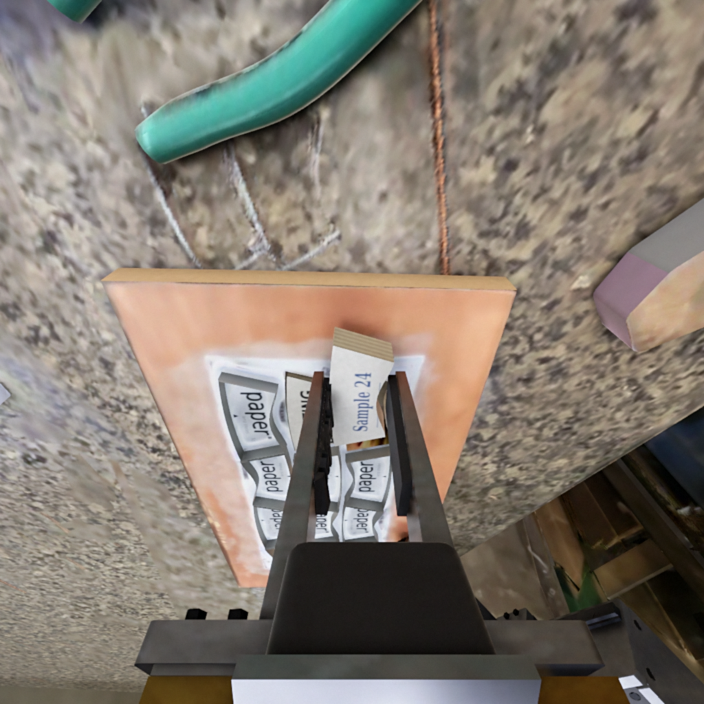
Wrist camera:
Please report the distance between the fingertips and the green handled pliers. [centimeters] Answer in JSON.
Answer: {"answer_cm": 10.6}
